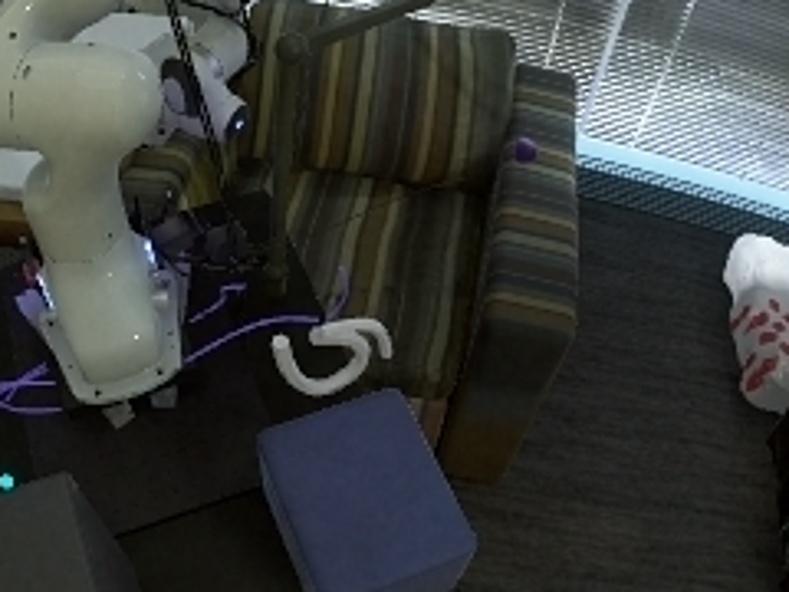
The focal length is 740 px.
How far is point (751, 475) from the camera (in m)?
1.807
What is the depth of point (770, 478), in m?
1.807
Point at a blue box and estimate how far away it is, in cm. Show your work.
Position in the image: (350, 494)
Opposite edges: (283, 540), (443, 476)
Apparent size = sqrt((443 - 283)**2 + (540 - 476)**2) = 172 px
Physical size ~ 17.3 cm
Distance = focal length * physical size / apparent size = 740 * 17.3 / 172 = 74.4 cm
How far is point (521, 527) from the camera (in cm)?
167.4
